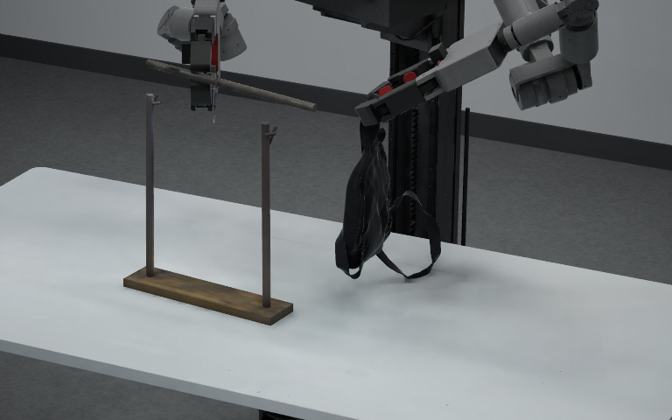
**For this image, is the wooden stand seen at (x=159, y=285) less than 2 m away from the camera?**
No

**Which is nearer to the camera, would you say: pixel (x=194, y=93) or pixel (x=431, y=101)?**
Pixel (x=194, y=93)

**Check whether the distance from the camera to the brown bar seen at (x=220, y=83) is below 9.3 m.**
Yes

**So how far away from us is the black backpack seen at (x=366, y=223) in this picture, in meters?**
4.34 m

